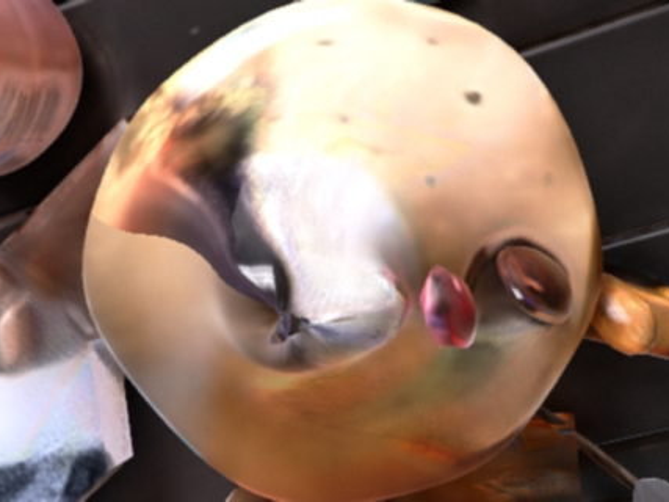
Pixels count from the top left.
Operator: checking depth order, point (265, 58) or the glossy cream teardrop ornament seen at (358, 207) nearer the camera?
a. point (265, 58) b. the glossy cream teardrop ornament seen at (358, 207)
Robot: b
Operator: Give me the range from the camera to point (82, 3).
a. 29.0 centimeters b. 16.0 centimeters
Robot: a
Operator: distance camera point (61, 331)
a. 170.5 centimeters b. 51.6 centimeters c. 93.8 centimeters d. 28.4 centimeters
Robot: d
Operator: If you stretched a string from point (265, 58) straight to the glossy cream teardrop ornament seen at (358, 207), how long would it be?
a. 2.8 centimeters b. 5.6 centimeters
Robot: b
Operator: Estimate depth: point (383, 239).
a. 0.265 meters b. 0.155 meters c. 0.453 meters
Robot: b
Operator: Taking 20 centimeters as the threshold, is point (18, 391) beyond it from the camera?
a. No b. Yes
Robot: b
